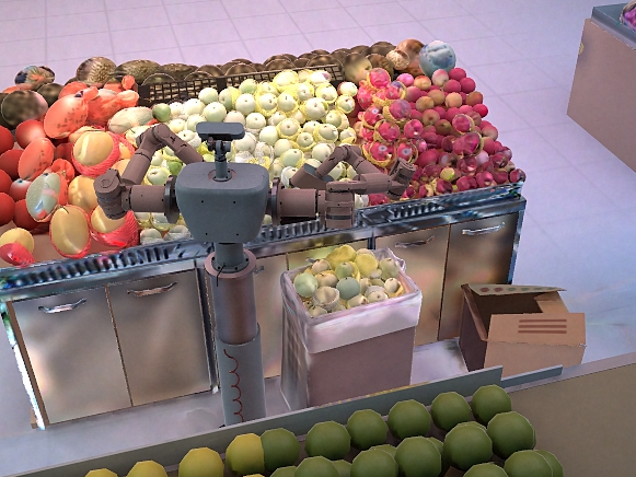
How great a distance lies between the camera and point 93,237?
125.62 inches

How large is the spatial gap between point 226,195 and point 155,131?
0.499m

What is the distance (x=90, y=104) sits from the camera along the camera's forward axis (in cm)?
349.2

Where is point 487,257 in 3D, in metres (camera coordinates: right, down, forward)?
(0.829, 0.094, 3.798)

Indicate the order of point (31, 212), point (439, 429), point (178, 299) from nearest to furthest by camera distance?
point (439, 429)
point (31, 212)
point (178, 299)

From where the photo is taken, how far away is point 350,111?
366.8 cm

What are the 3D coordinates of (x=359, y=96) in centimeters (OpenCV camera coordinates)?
(19.8, -67.4, 370.8)

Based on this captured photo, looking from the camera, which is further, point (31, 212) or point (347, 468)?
point (31, 212)

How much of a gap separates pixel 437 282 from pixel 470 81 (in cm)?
102.8

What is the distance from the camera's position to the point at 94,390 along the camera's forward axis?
3579mm

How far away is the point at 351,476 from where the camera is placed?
86.10 inches

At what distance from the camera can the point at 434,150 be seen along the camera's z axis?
3.684 m

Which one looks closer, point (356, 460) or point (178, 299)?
point (356, 460)

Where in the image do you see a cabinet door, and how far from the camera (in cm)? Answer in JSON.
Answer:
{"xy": [171, 314], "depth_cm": 345.4}

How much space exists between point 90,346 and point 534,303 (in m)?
2.131

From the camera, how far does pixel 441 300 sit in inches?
153.34

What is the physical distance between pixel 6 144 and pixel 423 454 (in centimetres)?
229.5

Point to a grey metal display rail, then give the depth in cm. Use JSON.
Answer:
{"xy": [120, 255], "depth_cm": 323.1}

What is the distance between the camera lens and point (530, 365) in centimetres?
361.0
